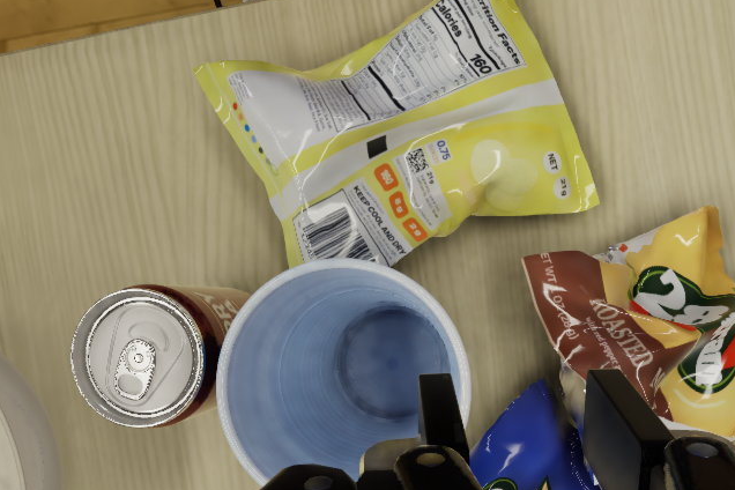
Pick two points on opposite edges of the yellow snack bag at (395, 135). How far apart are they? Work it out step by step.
Actual span ≈ 14.3 cm
Endpoints: (266, 191), (549, 69)
Span in the image = √((549 - 266)² + (191 - 69)²) = 308 px
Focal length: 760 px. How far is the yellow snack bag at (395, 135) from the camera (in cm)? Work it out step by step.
Distance = focal length · actual span / span in the image = 760 · 14.3 / 308 = 35.3 cm
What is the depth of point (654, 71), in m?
0.364
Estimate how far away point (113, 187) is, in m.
0.399
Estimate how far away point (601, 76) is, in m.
0.367
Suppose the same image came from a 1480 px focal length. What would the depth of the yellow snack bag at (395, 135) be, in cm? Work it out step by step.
Distance = focal length · actual span / span in the image = 1480 · 14.3 / 308 = 68.7 cm
